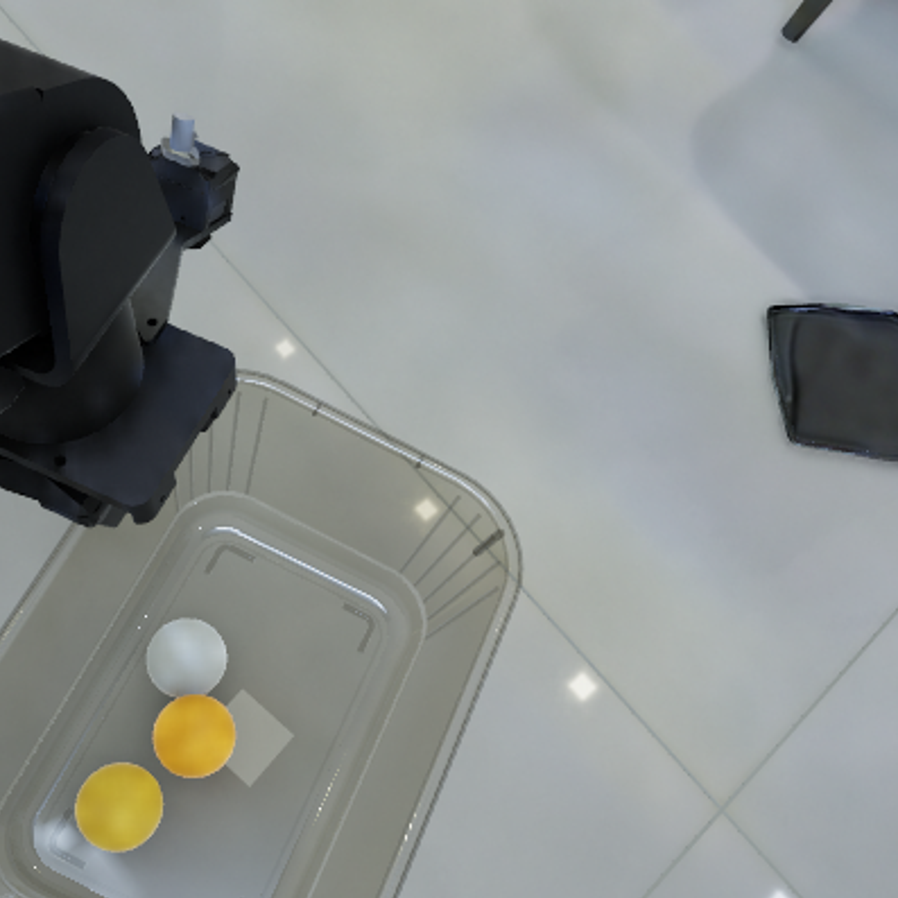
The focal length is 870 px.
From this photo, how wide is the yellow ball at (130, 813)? roughly 3.9 cm
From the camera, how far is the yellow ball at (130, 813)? I'd say 39.6 cm.
